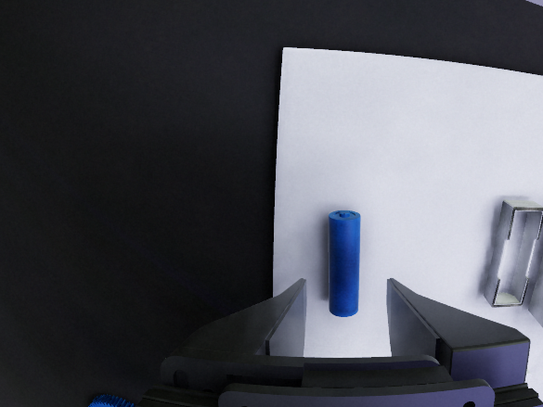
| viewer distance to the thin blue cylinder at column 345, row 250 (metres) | 0.17 |
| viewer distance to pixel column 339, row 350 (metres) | 0.20 |
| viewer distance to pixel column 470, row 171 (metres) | 0.16 |
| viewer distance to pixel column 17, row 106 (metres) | 0.20 |
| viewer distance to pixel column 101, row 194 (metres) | 0.20 |
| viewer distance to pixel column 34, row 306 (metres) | 0.24 |
